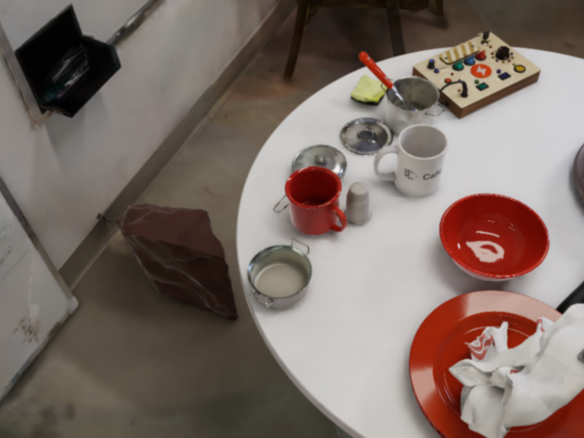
Comparing how far the white cloth at (512, 375) and the wooden busy board at (470, 78) are from the camera, the nearer is the white cloth.
The real-world distance between the white mug at (424, 163) and the wooden busy board at (470, 78) is approximately thirty centimetres.
From the viewpoint of this photo, the metal container at (271, 271) is one hundred nine centimetres away.
The picture puts the red bowl at (492, 228) at a depth of one hundred eleven centimetres.
